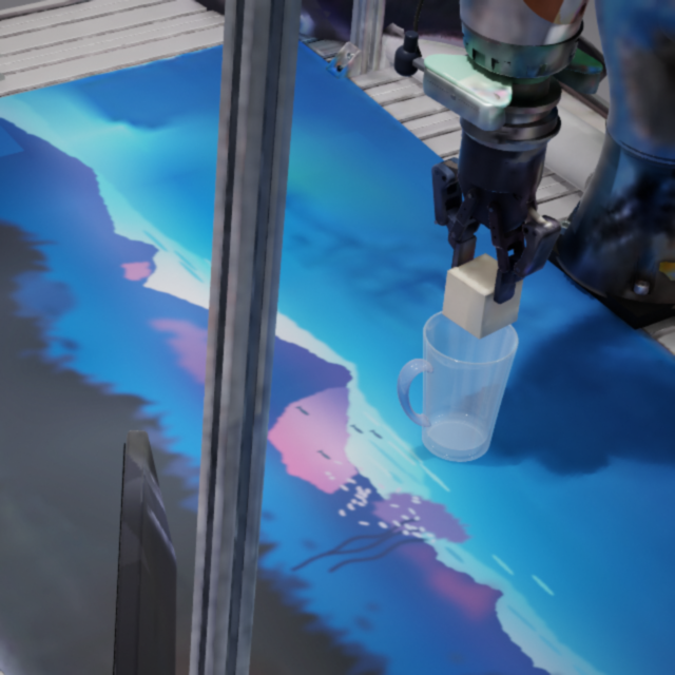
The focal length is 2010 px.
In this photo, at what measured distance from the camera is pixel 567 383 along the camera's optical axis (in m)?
2.06

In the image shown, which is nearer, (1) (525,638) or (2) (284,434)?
(1) (525,638)

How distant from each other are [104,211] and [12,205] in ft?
0.34

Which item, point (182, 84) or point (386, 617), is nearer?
point (386, 617)

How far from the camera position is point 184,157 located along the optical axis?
92.87 inches

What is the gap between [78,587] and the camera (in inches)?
69.45

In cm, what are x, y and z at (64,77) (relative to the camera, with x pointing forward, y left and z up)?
(249.9, 34.0, 32.4)

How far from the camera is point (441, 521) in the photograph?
187.3cm

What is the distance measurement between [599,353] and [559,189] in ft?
1.07

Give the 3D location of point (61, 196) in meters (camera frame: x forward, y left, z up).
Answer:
(2.270, 0.312, 0.159)

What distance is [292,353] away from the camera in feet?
6.78

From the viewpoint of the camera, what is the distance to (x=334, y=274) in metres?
2.19

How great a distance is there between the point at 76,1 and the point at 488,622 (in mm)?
1225

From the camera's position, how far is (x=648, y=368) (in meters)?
2.10

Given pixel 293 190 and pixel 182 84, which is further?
pixel 182 84

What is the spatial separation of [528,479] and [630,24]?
49.1 cm

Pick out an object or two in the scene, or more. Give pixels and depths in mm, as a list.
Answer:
- clear cup (450,362): 1863 mm
- black computer monitor (149,537): 1192 mm
- beige cube block (469,314): 1852 mm

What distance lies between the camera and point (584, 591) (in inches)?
71.33
